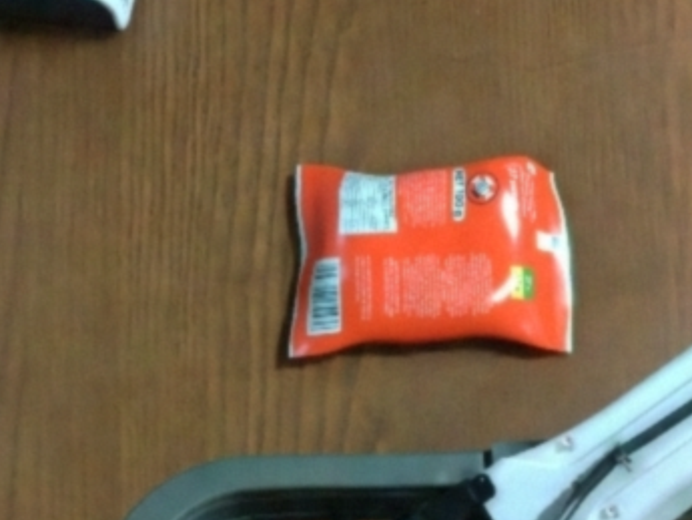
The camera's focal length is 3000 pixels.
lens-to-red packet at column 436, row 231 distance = 1.61 meters
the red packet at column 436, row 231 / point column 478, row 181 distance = 0.04 meters
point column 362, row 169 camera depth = 1.66 meters
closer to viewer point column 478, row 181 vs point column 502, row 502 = point column 502, row 502
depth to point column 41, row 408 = 1.61 meters
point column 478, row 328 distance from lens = 1.60 meters
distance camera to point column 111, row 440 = 1.60 meters
